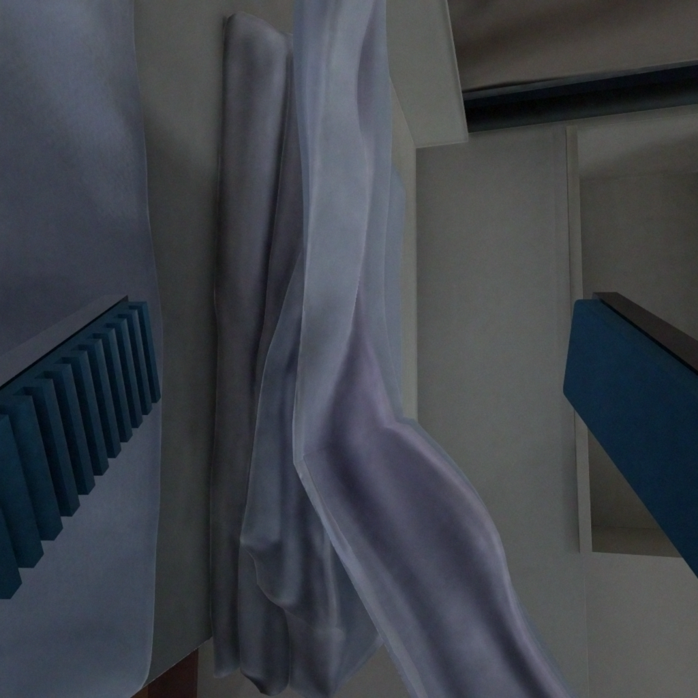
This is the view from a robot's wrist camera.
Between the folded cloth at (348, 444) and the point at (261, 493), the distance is 160 millimetres.
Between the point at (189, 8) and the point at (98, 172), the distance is 145 millimetres.
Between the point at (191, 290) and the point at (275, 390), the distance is 70 millimetres.
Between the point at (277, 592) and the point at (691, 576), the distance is 849 millimetres.
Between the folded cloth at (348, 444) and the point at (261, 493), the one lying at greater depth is the point at (261, 493).
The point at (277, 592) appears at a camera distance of 263 millimetres.
